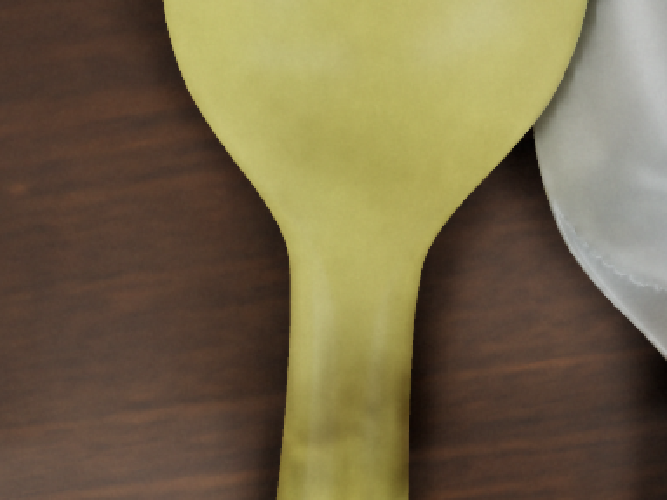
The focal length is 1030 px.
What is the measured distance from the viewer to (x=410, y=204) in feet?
0.294

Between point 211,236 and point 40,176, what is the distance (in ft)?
0.055

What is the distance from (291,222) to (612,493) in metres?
0.051

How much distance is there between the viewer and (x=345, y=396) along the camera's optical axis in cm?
10.0

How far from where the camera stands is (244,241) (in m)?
0.100

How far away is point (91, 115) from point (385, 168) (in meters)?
0.028

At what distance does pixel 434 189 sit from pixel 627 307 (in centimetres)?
2.3

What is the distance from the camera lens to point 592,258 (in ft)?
0.309

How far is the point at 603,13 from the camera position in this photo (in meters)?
0.082

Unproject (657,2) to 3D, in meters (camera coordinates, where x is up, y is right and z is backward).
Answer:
(0.019, 0.025, -0.080)

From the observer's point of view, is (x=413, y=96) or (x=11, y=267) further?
(x=11, y=267)

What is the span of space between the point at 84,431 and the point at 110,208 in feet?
0.087

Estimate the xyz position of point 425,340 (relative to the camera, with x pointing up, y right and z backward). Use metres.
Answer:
(-0.009, 0.009, -0.105)

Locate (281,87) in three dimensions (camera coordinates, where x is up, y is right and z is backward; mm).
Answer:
(13, -4, -80)

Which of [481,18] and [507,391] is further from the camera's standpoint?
[507,391]

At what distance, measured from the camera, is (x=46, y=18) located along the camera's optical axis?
9.1 centimetres

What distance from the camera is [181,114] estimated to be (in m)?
0.094

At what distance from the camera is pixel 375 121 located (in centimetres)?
8.1

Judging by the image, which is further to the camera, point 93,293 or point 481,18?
point 93,293

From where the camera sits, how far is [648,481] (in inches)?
4.47
